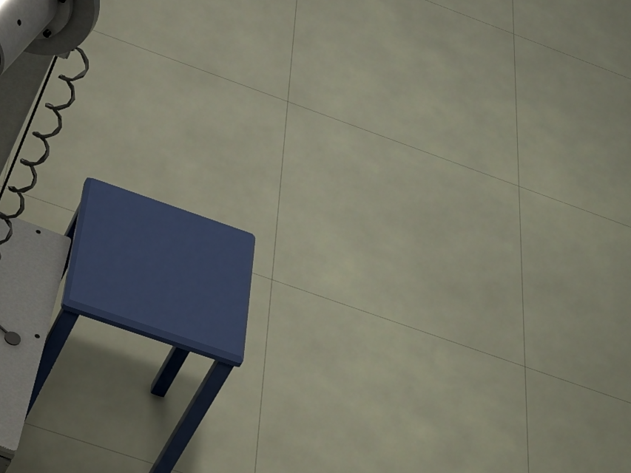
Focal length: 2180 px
| the point at (x=12, y=93) to the point at (x=45, y=314) straight line (metres) | 0.59 |
| depth at the blue stool near (x=181, y=262) (metres) | 3.86 |
| the point at (x=174, y=373)–the blue stool near (x=181, y=262) distance (metres) | 0.41 |
| true distance the point at (x=31, y=362) to the point at (x=206, y=296) (metres) | 0.37 |
| the point at (x=21, y=323) to the point at (x=13, y=129) straight line (metres) | 0.50 |
| the point at (x=13, y=129) camera distance (metres) | 3.27 |
